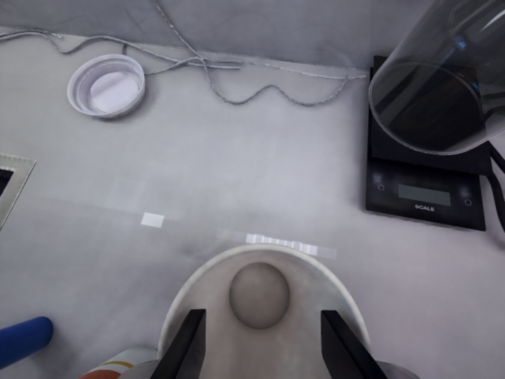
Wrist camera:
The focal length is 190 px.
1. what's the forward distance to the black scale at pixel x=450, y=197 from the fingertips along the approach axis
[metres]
0.102 m
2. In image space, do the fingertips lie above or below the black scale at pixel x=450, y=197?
below
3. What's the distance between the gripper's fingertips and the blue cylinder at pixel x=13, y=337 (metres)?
0.213 m
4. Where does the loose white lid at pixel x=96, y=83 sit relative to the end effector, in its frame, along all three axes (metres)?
0.209 m to the left; 0.209 m up; 0.154 m forward
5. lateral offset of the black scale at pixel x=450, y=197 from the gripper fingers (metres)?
0.195 m to the right
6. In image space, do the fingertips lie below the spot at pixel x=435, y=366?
no
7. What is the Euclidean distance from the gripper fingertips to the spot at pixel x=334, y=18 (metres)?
0.290 m
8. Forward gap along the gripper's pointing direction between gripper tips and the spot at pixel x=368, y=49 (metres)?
0.135 m
